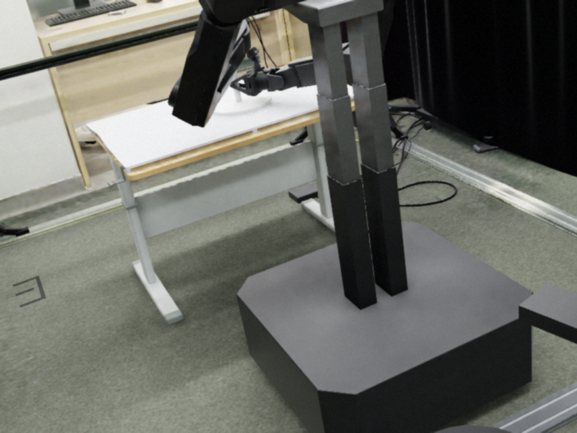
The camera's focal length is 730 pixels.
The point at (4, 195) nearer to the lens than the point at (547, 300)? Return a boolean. false
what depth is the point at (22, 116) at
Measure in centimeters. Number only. 325
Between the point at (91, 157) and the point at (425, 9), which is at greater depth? point at (91, 157)
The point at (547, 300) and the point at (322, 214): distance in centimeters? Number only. 182
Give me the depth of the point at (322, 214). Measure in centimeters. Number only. 282
